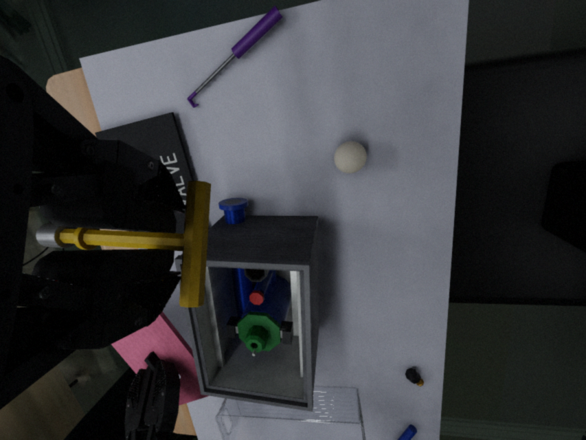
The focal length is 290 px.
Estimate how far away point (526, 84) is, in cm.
56.6
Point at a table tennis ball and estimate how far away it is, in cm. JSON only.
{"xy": [352, 152], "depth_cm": 35.0}
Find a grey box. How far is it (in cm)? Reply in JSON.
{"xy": [282, 278], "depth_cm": 46.8}
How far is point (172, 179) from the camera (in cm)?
17.2
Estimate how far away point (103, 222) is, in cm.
11.7
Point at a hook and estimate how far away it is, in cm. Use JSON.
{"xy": [251, 38], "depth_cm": 35.0}
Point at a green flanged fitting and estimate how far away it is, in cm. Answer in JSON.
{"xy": [266, 327], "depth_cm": 38.3}
